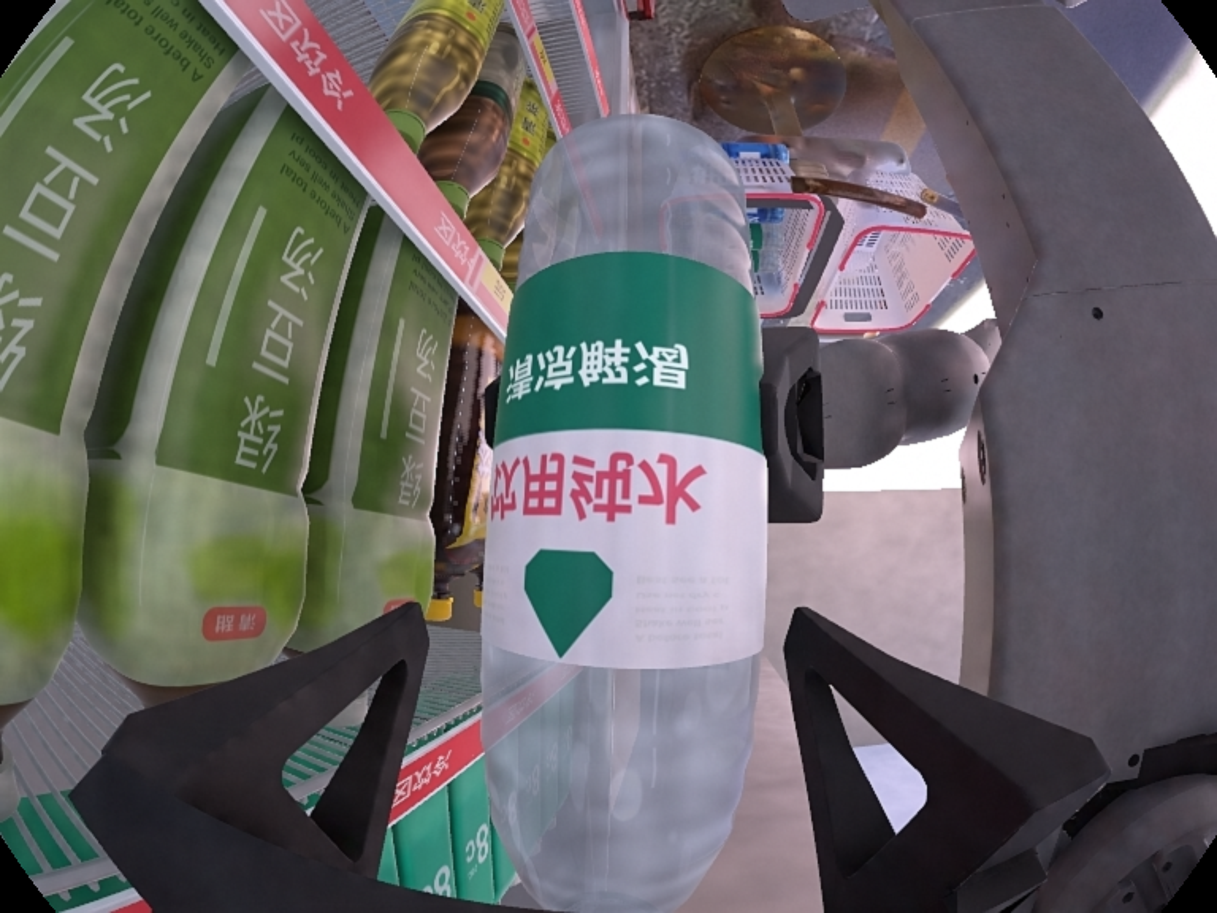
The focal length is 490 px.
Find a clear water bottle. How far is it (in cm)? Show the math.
Position in the image: (625, 295)
Edges: (488, 507), (766, 520)
Apparent size = sqrt((766 - 488)^2 + (520 - 507)^2) = 278 px
Real size: about 5.4 cm
Depth = focal length * real size / apparent size = 490 * 5.4 / 278 = 9.5 cm
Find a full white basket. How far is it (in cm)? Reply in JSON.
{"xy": [774, 306], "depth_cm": 112.9}
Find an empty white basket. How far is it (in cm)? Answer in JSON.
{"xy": [934, 275], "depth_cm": 92.9}
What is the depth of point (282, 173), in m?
0.120
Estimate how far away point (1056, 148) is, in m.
0.180
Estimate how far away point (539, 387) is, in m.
0.091
